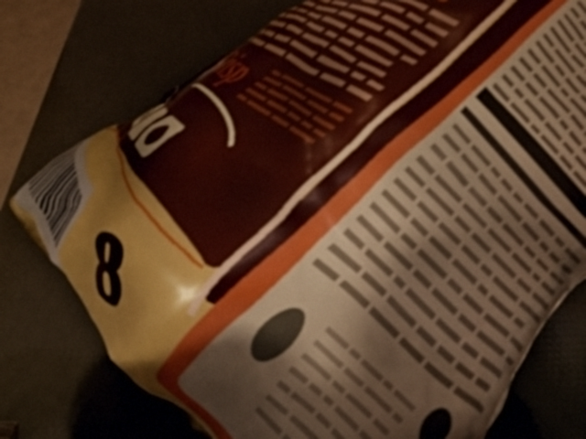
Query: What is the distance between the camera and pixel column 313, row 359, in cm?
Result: About 7.3 centimetres
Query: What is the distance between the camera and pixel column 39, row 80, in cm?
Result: About 123.8 centimetres
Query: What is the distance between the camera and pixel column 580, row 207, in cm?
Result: About 8.9 centimetres
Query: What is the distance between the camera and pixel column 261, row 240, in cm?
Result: About 7.1 centimetres
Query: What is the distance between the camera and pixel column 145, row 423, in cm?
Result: About 9.9 centimetres
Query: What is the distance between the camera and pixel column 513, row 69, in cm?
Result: About 9.1 centimetres
